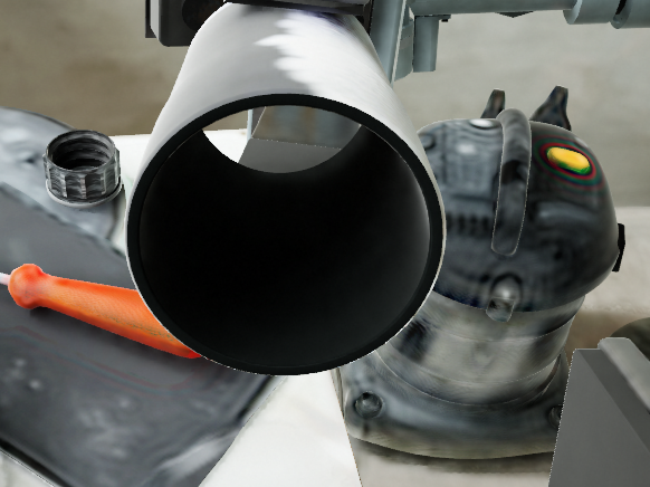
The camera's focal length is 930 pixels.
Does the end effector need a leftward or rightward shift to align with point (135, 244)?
Left
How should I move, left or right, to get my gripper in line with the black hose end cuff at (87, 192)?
Left
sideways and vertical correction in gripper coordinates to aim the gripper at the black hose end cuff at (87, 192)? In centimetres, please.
8.5 cm to the left and 11.8 cm down
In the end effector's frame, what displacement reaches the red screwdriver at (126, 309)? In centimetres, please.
5.3 cm to the left, 14.1 cm down and 31.1 cm forward
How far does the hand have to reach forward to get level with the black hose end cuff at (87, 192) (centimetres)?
Approximately 41.6 cm
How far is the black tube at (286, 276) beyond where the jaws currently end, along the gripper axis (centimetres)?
Approximately 6.7 cm
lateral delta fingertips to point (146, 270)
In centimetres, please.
1.8 cm to the left
